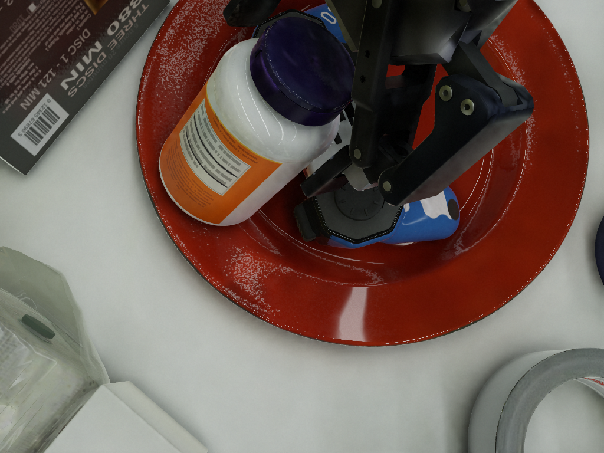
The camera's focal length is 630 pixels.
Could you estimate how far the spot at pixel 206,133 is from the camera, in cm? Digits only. 28.7
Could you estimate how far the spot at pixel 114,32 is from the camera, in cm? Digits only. 36.6
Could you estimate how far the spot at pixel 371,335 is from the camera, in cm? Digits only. 32.7
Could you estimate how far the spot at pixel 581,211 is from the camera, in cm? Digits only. 37.7
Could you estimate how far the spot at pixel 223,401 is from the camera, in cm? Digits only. 33.9
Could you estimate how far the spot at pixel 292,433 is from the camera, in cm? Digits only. 33.7
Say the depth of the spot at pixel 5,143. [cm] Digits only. 33.8
